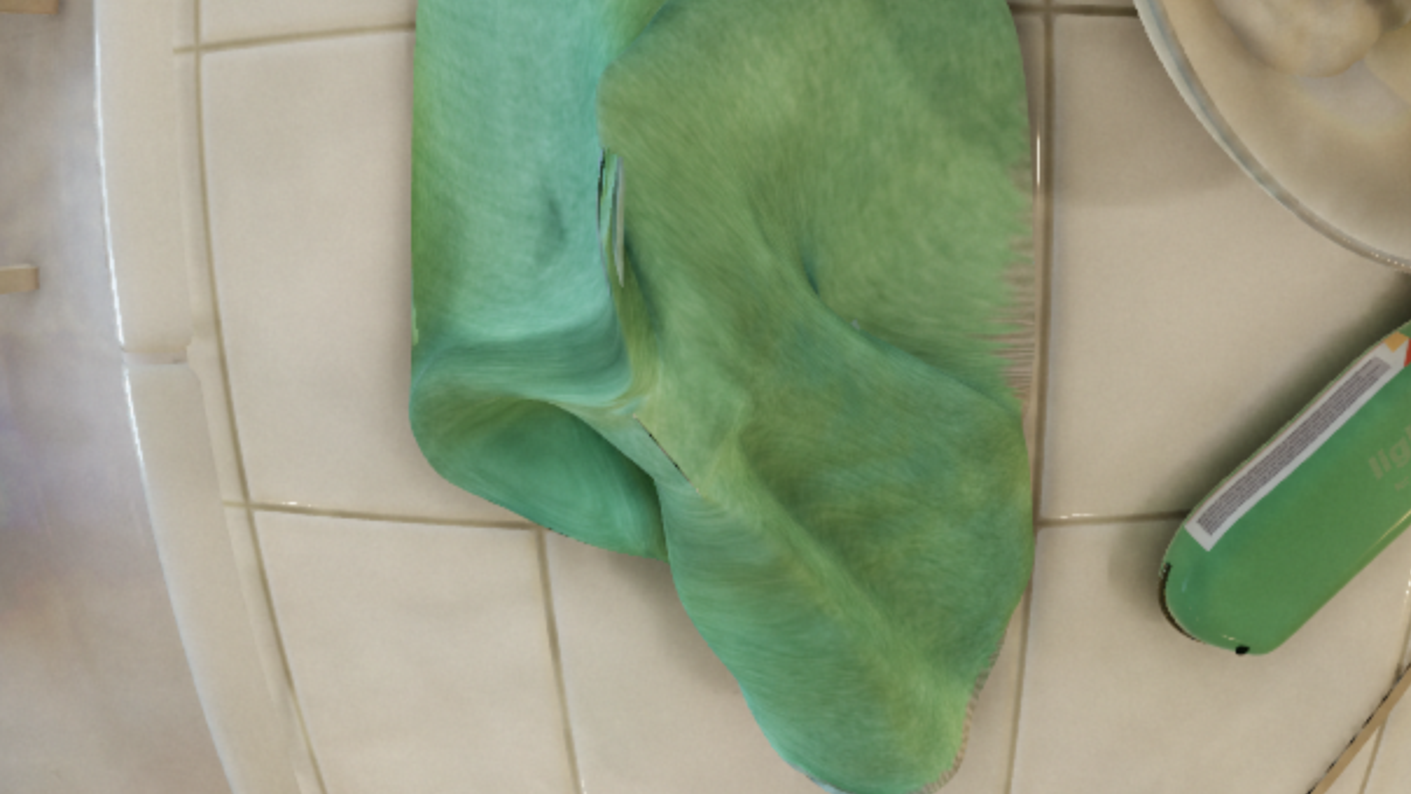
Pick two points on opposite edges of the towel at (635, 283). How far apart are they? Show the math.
Real size ≈ 12.9 cm
Opposite edges: (411, 283), (1034, 283)
Size in the image = 1034 − 411 = 623 px
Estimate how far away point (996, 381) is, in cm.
19.2
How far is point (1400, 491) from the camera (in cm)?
18.3
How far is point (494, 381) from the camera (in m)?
0.170
